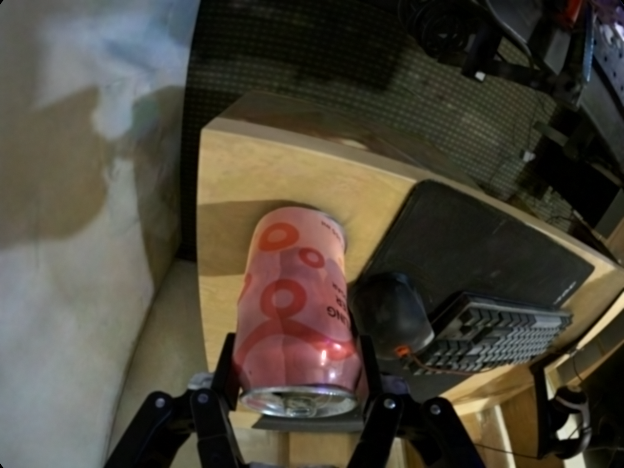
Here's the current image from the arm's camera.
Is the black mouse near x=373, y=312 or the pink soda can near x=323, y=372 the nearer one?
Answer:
the pink soda can
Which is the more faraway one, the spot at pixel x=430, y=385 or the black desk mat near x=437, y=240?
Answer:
the spot at pixel x=430, y=385
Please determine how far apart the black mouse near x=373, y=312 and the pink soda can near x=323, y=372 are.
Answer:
around 12.5 cm
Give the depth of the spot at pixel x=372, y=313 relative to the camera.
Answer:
around 20.9 cm
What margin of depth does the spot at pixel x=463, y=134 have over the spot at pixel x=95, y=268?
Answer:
around 40.3 cm
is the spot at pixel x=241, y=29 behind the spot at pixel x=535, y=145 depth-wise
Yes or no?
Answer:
no
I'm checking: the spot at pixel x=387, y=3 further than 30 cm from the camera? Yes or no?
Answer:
yes
